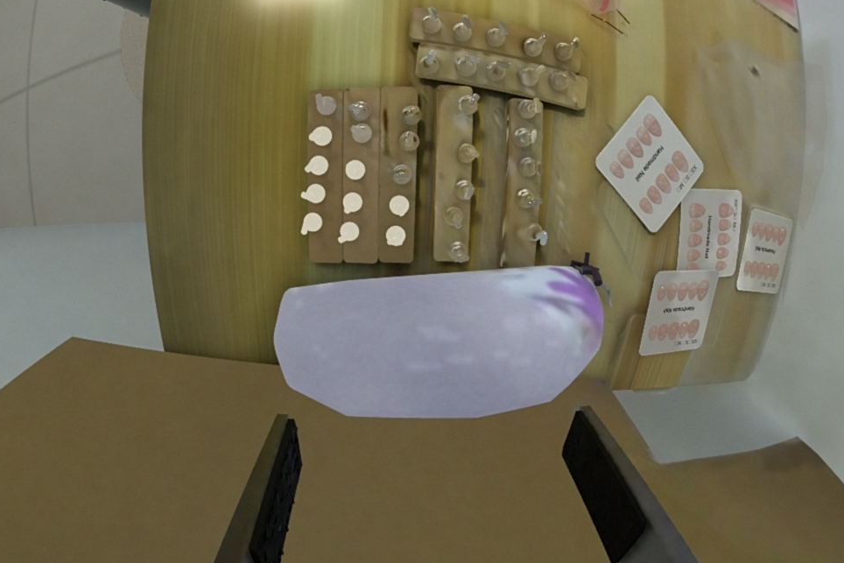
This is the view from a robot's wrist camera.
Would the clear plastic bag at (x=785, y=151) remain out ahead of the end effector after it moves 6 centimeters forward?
Yes.
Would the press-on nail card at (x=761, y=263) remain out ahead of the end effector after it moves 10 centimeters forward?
Yes.
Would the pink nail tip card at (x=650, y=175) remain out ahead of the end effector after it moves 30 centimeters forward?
No.
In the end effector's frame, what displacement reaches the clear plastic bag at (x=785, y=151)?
Right 33.4 centimeters, up 13.4 centimeters, forward 13.4 centimeters.
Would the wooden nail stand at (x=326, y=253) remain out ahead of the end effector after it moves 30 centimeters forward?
No.
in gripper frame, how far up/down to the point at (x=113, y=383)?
Down 6.0 centimeters.
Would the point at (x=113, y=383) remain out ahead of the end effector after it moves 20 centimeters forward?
No.
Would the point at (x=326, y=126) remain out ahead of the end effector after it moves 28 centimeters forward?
No.
